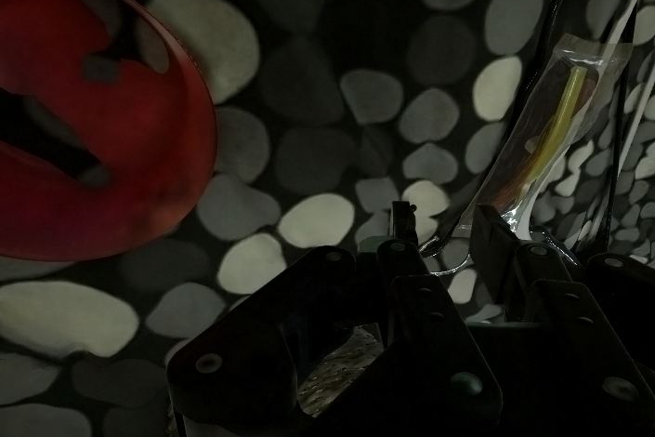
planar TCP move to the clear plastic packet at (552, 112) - right by 9.0 cm and up by 2.0 cm
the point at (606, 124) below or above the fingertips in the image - above
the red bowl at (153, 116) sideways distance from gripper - left by 13.3 cm
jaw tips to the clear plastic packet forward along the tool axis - 12.9 cm
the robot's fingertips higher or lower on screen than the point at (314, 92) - lower
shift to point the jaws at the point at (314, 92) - left by 5.7 cm and up by 3.8 cm
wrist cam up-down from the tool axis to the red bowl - up by 3.0 cm
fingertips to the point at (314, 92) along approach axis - 8.6 cm
